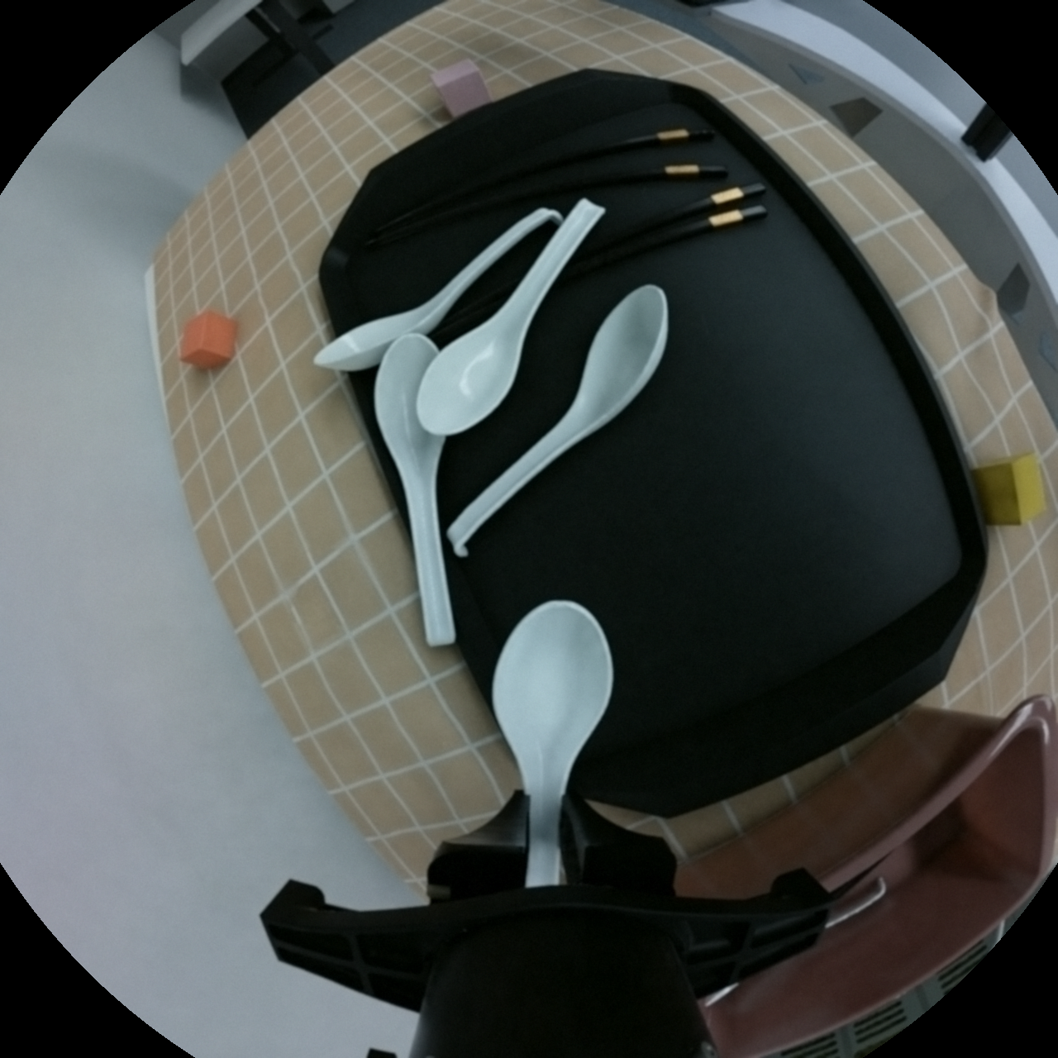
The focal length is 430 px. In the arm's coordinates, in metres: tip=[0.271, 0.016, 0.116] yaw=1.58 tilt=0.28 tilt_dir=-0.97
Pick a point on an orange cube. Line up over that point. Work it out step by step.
Orange cube: pixel (207, 331)
Where the gripper would land: (568, 736)
Gap right in the image ~ -0.268 m
Gap up in the image ~ 0.261 m
Image right, in the arm's axes = (cos(yaw), sin(yaw)) = (cos(1.58), sin(1.58)) = (-0.009, 1.000)
Image up, in the arm's axes = (-sin(yaw), cos(yaw)) = (-1.000, -0.009)
Move = gap right * image right + gap up * image up = -0.268 * (-0.009, 1.000) + 0.261 * (-1.000, -0.009) = (-0.259, -0.270) m
Target = tip + move = (0.271, 0.016) + (-0.259, -0.270) = (0.012, -0.254) m
Distance to move = sqrt((-0.259)**2 + (-0.270)**2) = 0.374 m
Lined up before moving (within 0.02 m)? 0.374 >= 0.02, so no
